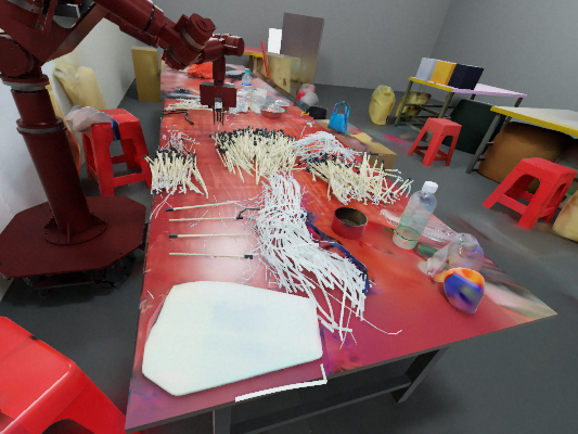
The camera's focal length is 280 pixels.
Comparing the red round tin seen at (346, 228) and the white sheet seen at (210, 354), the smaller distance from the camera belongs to the white sheet.
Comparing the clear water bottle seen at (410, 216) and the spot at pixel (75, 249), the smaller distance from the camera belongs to the clear water bottle seen at (410, 216).
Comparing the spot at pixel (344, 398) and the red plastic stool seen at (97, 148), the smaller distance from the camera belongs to the spot at pixel (344, 398).
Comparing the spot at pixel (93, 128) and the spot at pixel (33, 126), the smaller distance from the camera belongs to the spot at pixel (33, 126).
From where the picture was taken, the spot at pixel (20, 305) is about 1.175 m away.
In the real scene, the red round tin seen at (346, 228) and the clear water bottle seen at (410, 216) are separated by 0.170 m, point to point.
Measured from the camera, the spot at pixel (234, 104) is 1.128 m away.
